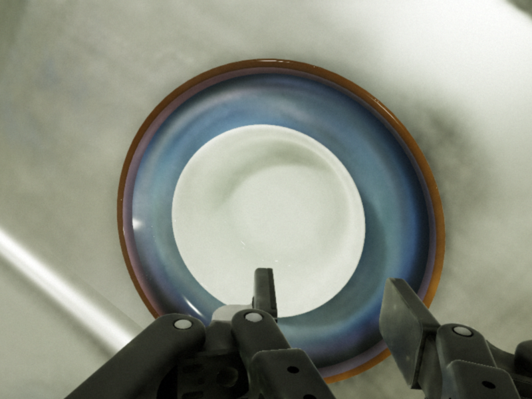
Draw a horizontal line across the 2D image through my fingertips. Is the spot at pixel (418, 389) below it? yes
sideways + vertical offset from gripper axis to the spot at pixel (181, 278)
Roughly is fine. left: 8 cm, then down: 6 cm
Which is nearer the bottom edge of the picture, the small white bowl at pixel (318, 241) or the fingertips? the fingertips
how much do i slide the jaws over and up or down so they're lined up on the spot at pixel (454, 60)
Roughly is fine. right: 9 cm, then up: 9 cm
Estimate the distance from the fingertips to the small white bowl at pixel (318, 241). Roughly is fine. 13 cm
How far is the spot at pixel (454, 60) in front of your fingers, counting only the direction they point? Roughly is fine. 12 cm
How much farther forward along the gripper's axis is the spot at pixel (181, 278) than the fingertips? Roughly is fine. 16 cm
